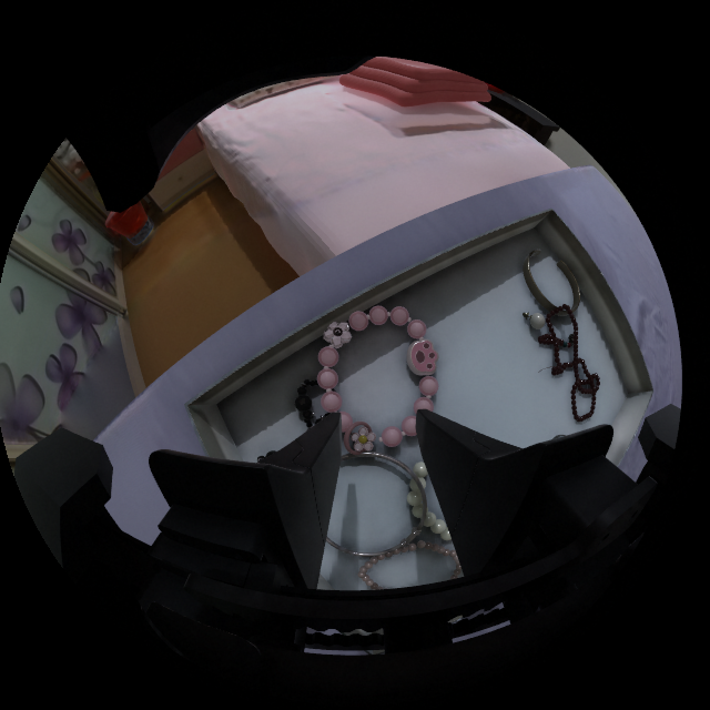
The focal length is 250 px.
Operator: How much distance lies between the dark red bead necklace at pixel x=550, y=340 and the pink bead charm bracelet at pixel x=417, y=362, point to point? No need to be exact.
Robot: 5 inches
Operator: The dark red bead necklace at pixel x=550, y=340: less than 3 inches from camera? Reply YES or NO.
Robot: NO
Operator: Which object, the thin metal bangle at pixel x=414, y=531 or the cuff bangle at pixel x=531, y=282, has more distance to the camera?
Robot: The cuff bangle
